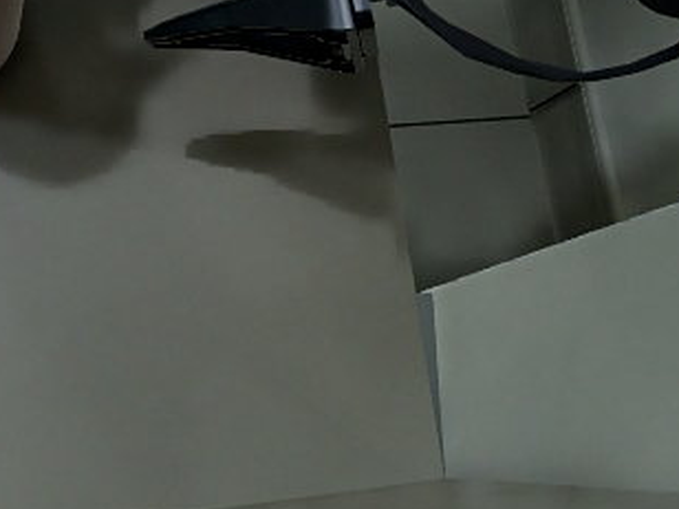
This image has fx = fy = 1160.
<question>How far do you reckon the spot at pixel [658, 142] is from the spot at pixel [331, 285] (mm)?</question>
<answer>around 419 mm</answer>
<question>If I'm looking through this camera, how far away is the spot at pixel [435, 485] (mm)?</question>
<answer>around 485 mm</answer>
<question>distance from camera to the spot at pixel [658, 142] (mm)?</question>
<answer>around 861 mm</answer>
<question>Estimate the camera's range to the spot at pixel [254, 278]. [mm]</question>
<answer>around 509 mm</answer>
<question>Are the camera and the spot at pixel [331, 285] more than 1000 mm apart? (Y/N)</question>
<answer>N</answer>
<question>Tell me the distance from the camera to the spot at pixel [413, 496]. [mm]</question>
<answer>around 446 mm</answer>
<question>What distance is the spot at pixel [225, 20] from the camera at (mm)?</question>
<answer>around 402 mm</answer>
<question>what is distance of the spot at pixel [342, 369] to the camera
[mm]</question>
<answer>around 515 mm</answer>
